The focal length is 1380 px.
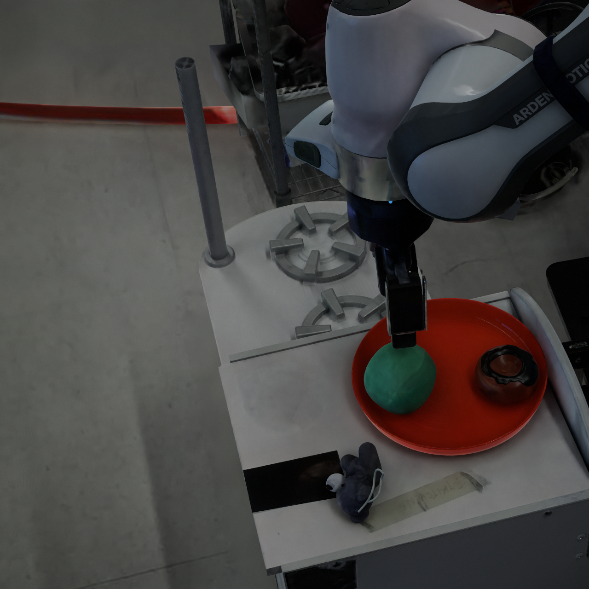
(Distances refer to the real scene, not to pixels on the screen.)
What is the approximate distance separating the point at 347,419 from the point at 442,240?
52.13 inches

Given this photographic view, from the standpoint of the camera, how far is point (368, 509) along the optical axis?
1214 mm

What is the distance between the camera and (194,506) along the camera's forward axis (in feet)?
7.33

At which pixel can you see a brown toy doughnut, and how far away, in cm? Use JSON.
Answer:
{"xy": [505, 379], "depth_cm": 127.0}

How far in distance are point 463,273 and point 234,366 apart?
1230 millimetres

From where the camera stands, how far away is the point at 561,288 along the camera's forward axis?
1.53 meters

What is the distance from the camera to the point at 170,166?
2.79m

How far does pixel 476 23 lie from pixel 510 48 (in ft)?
0.11

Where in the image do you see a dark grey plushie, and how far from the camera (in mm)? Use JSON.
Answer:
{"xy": [356, 499], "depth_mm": 1200}

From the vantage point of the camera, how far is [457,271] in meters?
2.53

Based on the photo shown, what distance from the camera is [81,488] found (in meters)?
2.28

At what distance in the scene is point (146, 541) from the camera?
86.49 inches

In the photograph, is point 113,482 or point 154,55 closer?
point 113,482

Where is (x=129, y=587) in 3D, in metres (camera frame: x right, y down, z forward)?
(-0.256, 0.455, 2.142)

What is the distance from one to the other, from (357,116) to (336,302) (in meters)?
0.81

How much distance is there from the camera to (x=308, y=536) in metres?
1.22

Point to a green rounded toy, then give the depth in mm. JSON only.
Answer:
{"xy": [407, 385], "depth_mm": 1255}

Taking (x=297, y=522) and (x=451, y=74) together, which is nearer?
(x=451, y=74)

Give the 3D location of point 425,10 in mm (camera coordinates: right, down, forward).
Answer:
(96, -209, 1017)

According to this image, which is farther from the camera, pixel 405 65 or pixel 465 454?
pixel 465 454
